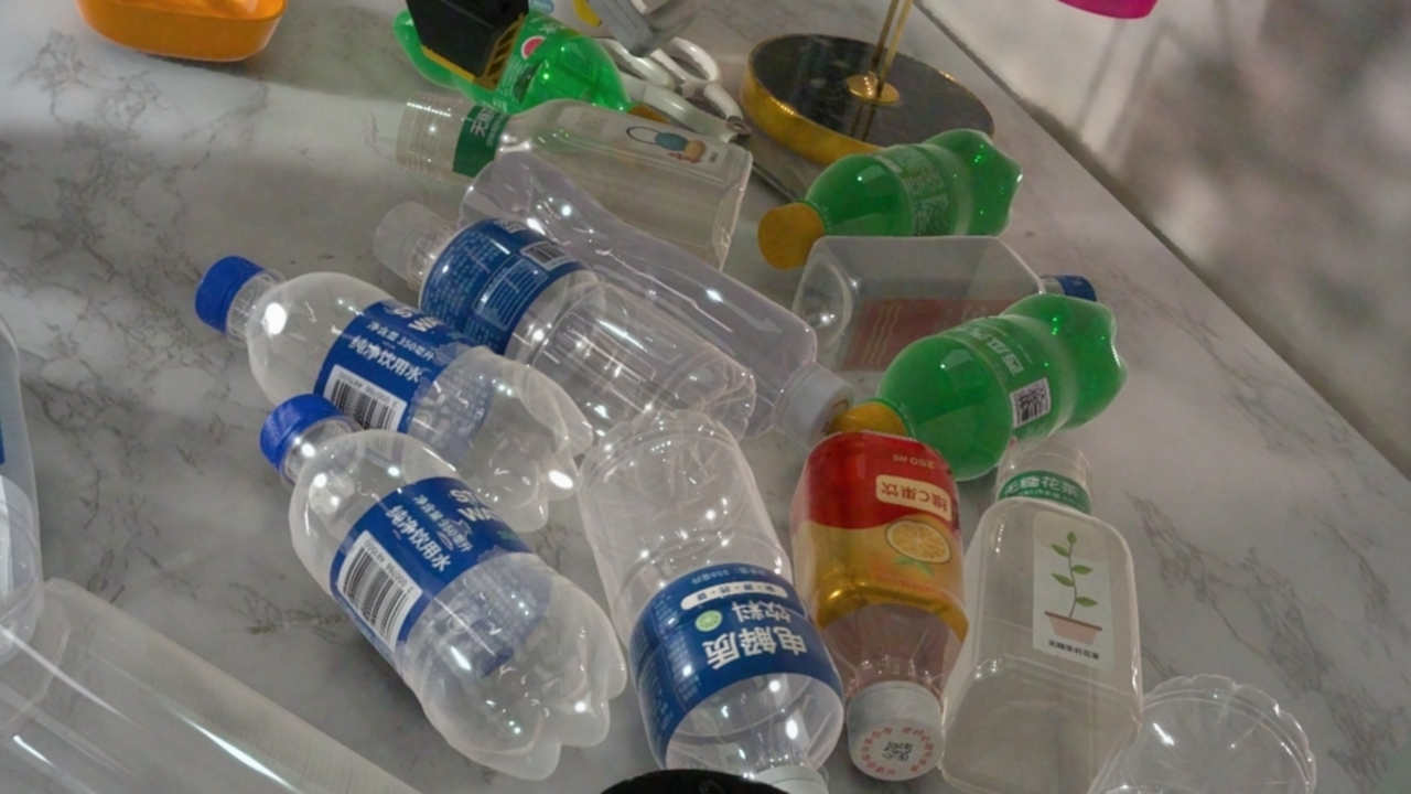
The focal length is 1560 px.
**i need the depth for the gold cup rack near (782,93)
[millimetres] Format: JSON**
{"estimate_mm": 897}

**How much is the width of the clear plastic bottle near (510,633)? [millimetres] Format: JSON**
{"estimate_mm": 55}

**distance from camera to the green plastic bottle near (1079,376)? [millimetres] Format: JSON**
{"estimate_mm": 670}

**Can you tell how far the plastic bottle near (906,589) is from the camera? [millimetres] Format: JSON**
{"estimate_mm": 523}

